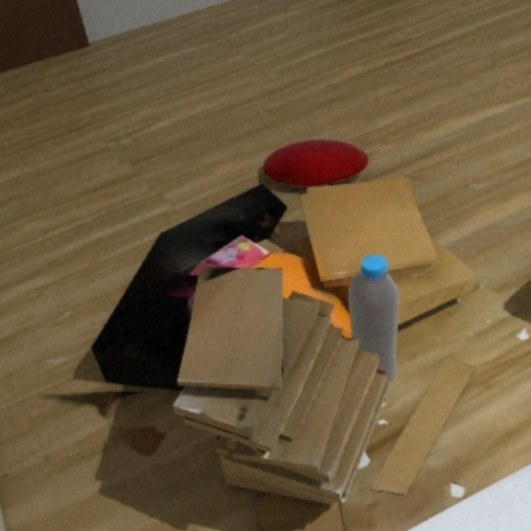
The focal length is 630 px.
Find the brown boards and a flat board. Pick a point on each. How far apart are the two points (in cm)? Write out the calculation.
Brown boards: pixel (343, 234), depth ~ 102.7 cm
Flat board: pixel (308, 527), depth ~ 77.5 cm
Difference across the image ~ 41.2 cm
Depth difference = 102.7 - 77.5 = 25.2 cm
Straight-line distance = sqrt(difference across the image**2 + depth difference**2) = sqrt(41.2**2 + 25.2**2) = 48.3 cm
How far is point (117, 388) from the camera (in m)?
1.005
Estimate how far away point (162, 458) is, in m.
0.894
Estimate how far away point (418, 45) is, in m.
1.721
